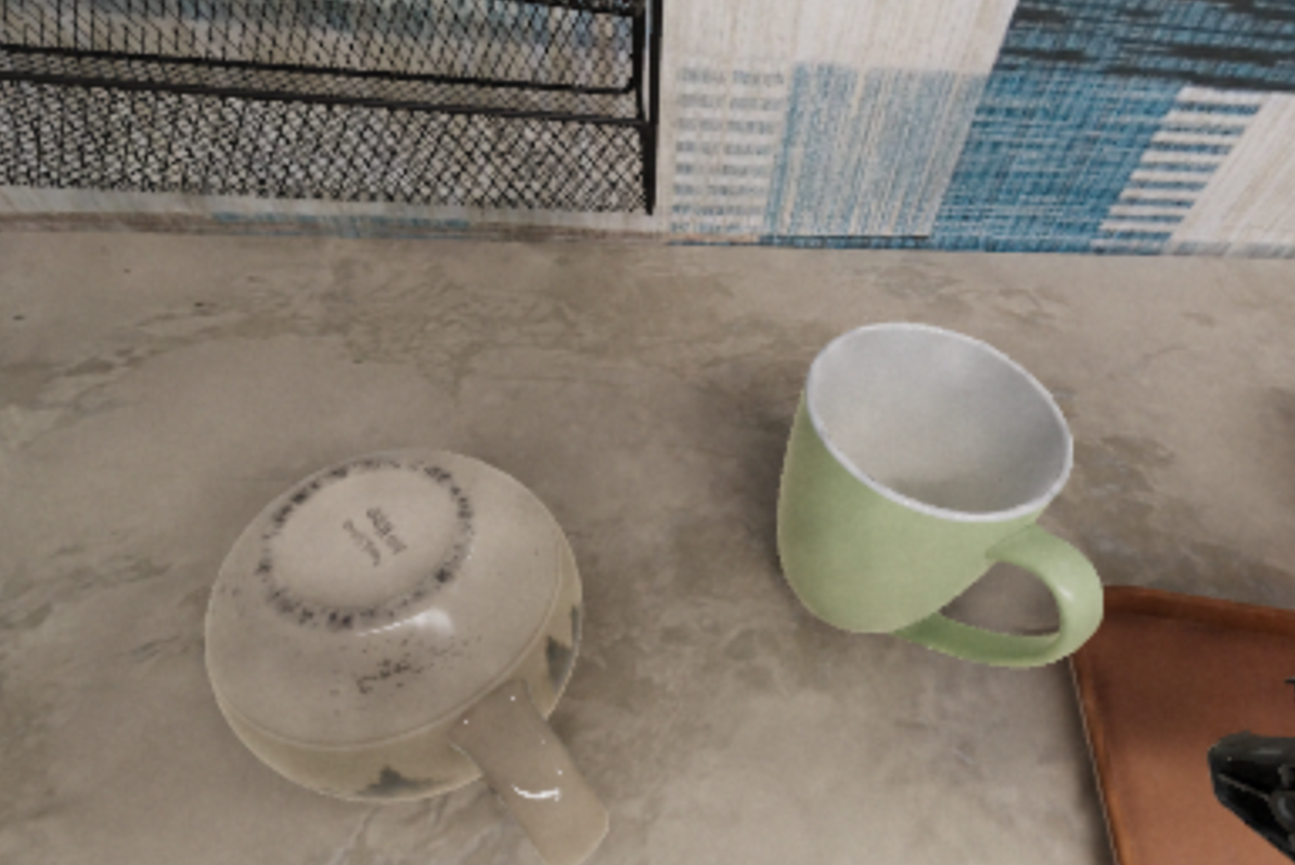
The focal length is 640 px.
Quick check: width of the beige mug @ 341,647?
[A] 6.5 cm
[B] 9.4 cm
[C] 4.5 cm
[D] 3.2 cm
[B] 9.4 cm
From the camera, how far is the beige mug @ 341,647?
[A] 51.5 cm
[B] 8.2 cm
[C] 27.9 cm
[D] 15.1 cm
[D] 15.1 cm
